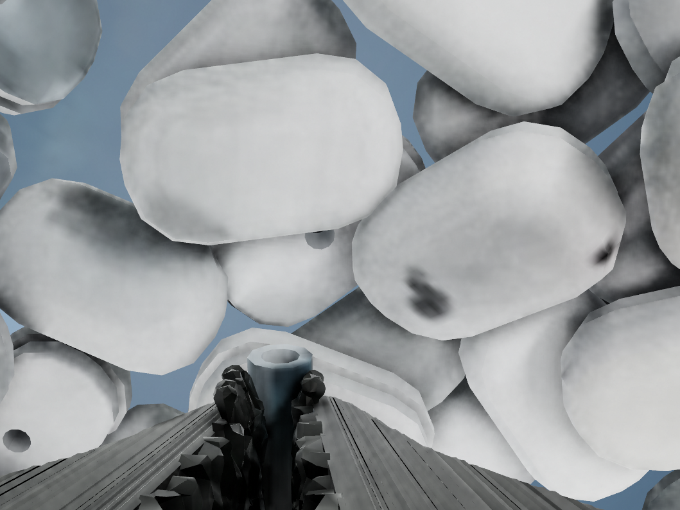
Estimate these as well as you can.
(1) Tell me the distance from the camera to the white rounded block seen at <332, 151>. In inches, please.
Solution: 3.9
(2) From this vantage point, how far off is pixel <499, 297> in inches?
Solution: 3.9
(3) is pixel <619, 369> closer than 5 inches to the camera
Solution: yes
